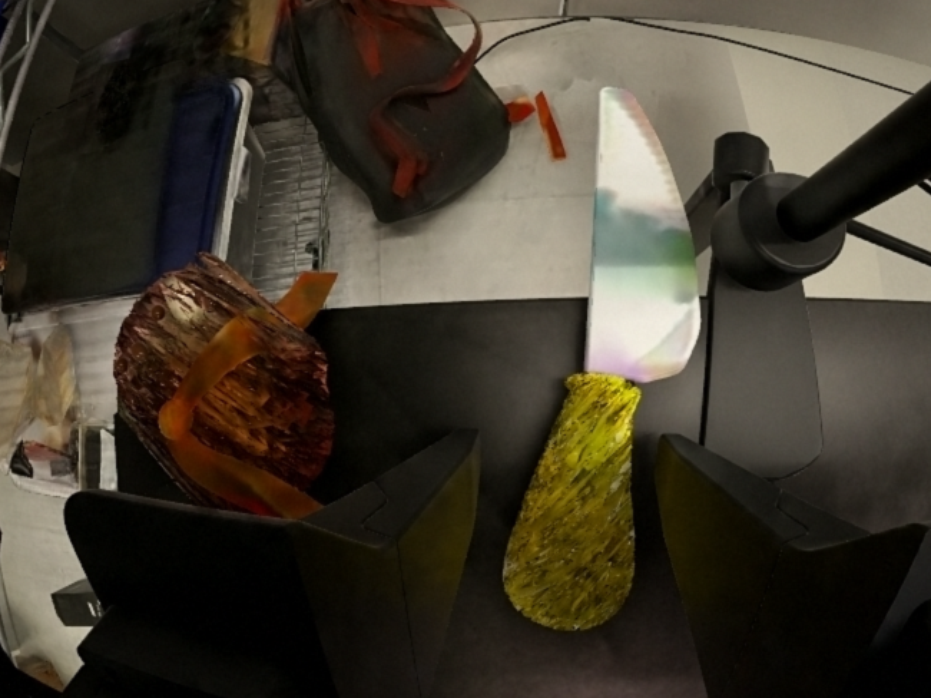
Question: wrist camera: gripper needs up or down to point at pixel (656, 212)?
Answer: Up

Question: Relative to the claw's center line in the wrist camera, how far up or down is pixel (728, 333)?
Answer: 24 millimetres up

Question: How far does the hand need to go straight ahead to be even with pixel (383, 432)?
Answer: 6 millimetres

Question: Is it a move to the right to line the TCP up with pixel (728, 333)? Yes or no?
Answer: Yes

Question: Determine whether the gripper is lined up with pixel (383, 432) to a tolerance of 20 millimetres. Yes or no?
Answer: No

Question: How far is it, along the gripper's heading, from the fingertips to pixel (656, 212)?
Answer: 25 millimetres

Question: How far to go forward till I'm level with pixel (728, 333)?
Answer: 15 millimetres

